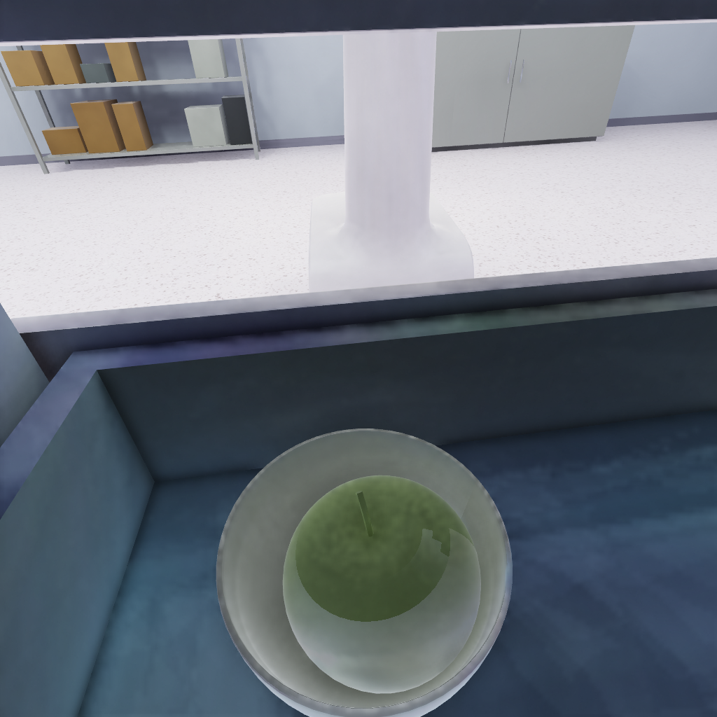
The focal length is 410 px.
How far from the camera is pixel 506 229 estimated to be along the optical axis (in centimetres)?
176.1

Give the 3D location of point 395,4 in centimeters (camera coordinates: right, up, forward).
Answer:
(1.3, 12.3, 14.1)

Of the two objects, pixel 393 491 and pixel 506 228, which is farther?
pixel 506 228

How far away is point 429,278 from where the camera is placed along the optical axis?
84.3 cm

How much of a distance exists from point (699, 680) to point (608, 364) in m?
0.143

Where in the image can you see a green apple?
[413,573]

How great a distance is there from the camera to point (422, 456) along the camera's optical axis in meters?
0.184

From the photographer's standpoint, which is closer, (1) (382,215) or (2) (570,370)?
(2) (570,370)

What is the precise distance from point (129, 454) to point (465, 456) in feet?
0.618

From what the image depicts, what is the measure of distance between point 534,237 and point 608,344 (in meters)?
1.640

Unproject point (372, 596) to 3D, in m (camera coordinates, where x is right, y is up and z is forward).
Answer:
(0.004, -0.073, 0.124)

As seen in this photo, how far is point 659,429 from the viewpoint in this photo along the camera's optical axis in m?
0.259

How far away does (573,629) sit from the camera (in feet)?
0.558

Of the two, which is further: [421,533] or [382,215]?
[382,215]

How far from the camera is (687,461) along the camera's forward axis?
0.781 ft

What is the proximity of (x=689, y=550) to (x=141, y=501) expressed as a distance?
27.8 cm

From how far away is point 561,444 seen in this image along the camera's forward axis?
25.2cm

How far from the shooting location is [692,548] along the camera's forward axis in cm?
19.6
